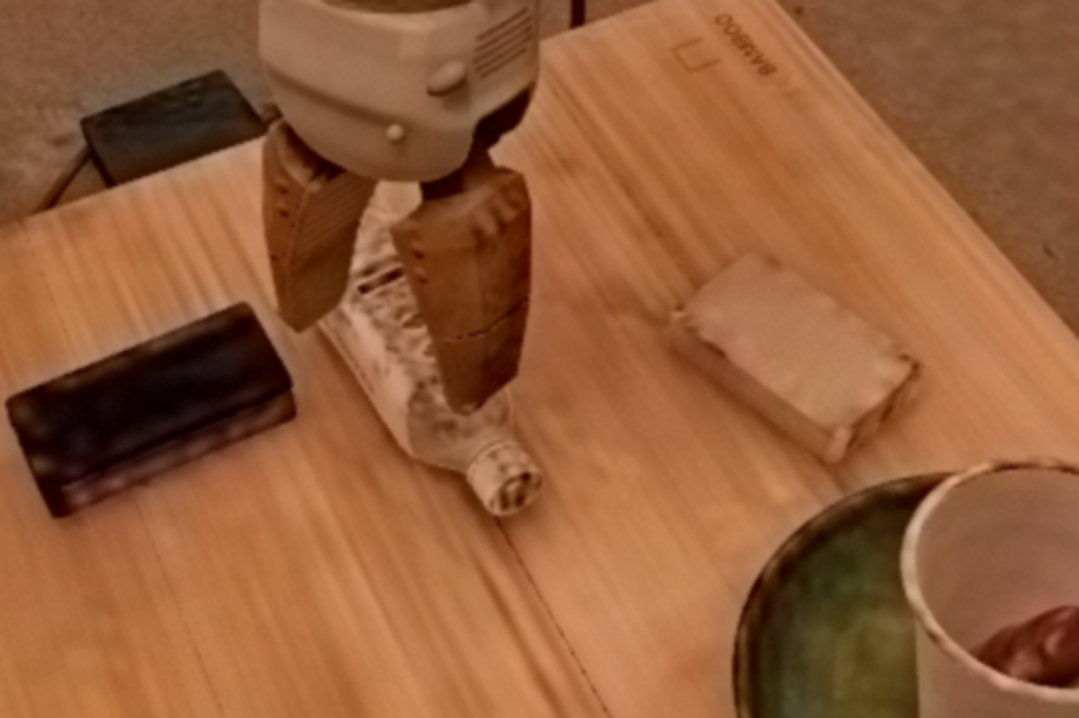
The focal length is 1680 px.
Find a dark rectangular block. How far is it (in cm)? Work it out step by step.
Position in the image: (249, 393)
Edges: (27, 461), (277, 354)
Size in pixels = √((277 − 27)² + (461 − 354)²) = 272 px
Real size ≈ 12.8 cm
Distance from the camera = focal length × real size ÷ size in pixels = 1680 × 12.8 ÷ 272 = 79.1 cm
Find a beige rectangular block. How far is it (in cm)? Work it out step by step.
Position in the image: (850, 380)
Edges: (703, 285), (886, 420)
Size in pixels = √((886 − 703)² + (420 − 285)²) = 227 px
Real size ≈ 11.0 cm
Distance from the camera = focal length × real size ÷ size in pixels = 1680 × 11.0 ÷ 227 = 81.4 cm
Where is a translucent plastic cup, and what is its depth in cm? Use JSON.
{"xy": [984, 545], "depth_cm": 64.6}
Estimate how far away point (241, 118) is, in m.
1.529
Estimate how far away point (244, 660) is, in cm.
74.8
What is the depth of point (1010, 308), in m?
0.831
